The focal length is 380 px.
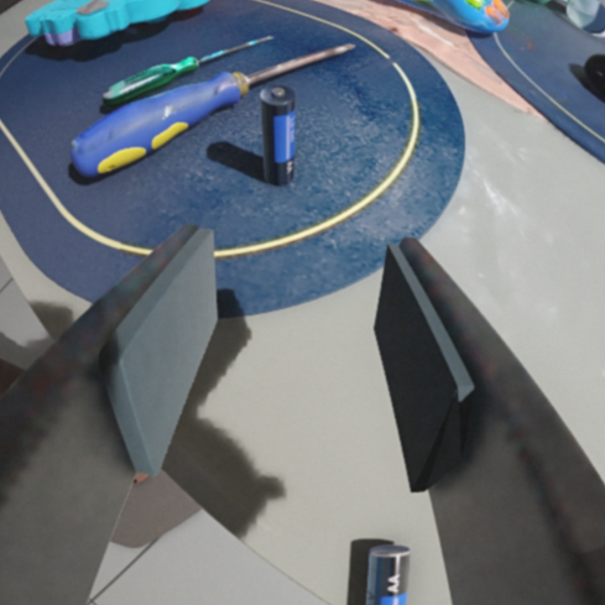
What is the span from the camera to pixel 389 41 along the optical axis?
23.3cm

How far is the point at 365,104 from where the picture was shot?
199mm

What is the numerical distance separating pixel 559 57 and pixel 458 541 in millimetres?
417

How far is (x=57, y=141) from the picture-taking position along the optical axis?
0.610 ft

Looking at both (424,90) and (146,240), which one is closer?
(146,240)

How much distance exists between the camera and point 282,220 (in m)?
0.165

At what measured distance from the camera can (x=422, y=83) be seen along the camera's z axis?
0.695 feet

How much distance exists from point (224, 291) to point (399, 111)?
0.482 ft

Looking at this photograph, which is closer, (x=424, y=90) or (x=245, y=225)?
(x=245, y=225)

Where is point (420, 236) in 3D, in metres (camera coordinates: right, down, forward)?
(0.053, -0.029, 0.164)

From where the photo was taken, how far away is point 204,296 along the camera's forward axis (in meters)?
0.070

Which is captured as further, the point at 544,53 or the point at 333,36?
the point at 544,53

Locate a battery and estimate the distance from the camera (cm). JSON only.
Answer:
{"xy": [282, 126], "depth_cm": 13.8}

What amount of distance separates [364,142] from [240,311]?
0.112 m

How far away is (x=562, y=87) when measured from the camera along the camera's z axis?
0.754ft

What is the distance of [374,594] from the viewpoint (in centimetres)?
10.0

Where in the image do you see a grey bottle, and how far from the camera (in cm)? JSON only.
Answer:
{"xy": [604, 5], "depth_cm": 25.0}

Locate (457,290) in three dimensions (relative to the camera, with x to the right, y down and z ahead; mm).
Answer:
(23, -2, 53)

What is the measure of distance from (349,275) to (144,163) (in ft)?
0.399
